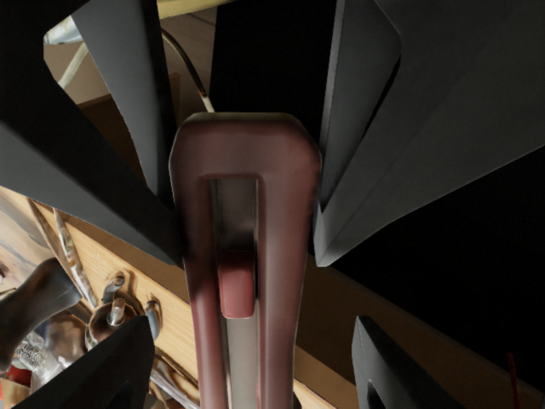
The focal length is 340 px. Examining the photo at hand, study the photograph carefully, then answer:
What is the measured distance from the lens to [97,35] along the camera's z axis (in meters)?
0.068

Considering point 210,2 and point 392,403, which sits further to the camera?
point 210,2

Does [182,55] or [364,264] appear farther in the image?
[364,264]

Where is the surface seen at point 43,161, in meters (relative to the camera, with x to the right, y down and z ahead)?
(-0.026, -0.005, 0.038)

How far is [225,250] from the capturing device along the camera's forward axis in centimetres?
9.3

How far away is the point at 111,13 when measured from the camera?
0.066m

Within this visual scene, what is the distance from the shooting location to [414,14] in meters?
0.035

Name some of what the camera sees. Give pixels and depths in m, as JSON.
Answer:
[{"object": "thin cord", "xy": [177, 48], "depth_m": 0.345}, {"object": "springs", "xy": [31, 359], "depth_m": 0.293}, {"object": "red utility knife", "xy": [254, 171], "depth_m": 0.076}]

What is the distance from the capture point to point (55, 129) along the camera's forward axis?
39 millimetres

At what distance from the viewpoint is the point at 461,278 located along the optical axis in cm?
71.0

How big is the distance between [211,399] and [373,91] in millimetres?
105

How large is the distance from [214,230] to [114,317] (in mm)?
172

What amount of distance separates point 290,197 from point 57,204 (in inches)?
1.82

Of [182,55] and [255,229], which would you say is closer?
[255,229]

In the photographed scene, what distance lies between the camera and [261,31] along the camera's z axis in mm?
654

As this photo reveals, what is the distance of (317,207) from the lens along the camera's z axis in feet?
0.283

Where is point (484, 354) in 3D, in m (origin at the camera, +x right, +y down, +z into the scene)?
(0.495, 0.351, 0.785)

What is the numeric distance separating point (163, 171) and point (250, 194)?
22 mm
